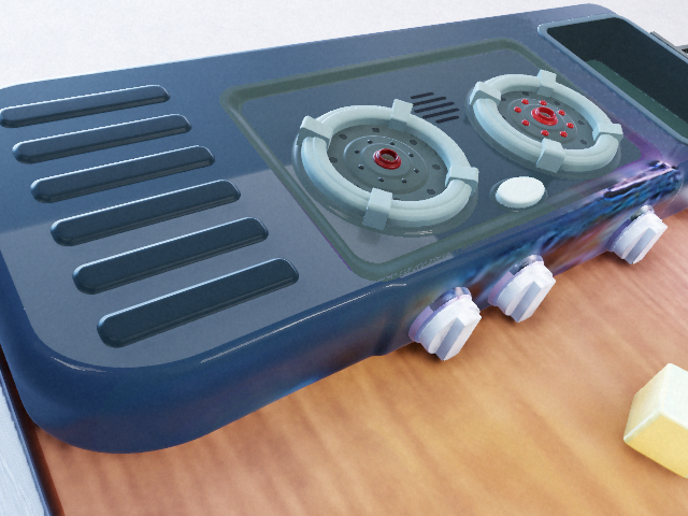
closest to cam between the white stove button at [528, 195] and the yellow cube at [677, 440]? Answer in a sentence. Depth-wise, of the white stove button at [528, 195] and the yellow cube at [677, 440], the nearer is the yellow cube.
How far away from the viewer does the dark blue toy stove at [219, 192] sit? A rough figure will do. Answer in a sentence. Measured from the camera, the dark blue toy stove at [219, 192] is 25 cm away.
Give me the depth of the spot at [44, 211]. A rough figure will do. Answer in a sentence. Looking through the camera, the spot at [44, 211] is about 23 cm away.
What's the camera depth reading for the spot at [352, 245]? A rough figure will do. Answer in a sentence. The distance between the lens and the spot at [352, 245] is 25 cm.
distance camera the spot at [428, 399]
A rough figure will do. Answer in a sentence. The z-distance from the camera to the spot at [428, 399] is 26 cm.
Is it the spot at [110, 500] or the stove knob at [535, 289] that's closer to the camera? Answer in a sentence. Comparing the spot at [110, 500] and the stove knob at [535, 289], the smaller distance from the camera belongs to the spot at [110, 500].
